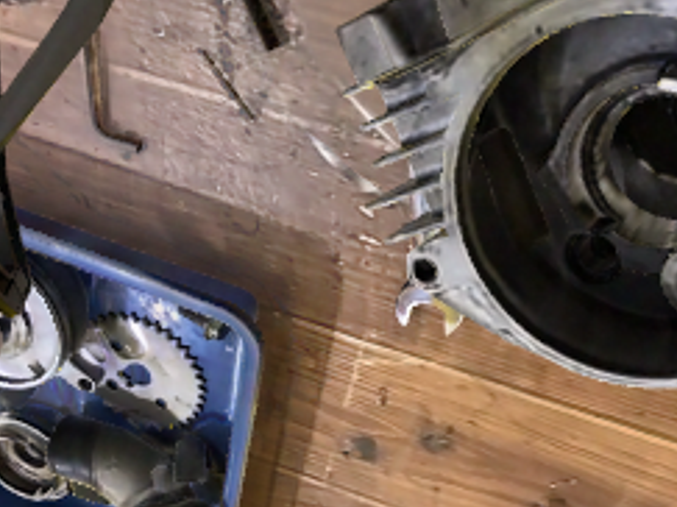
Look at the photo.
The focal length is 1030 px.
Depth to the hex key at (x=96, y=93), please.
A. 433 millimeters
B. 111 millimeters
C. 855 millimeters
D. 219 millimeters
A
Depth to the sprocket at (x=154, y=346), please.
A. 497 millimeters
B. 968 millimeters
A
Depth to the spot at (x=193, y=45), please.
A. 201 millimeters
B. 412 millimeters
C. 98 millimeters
B
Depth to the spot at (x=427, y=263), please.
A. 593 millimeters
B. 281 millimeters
B
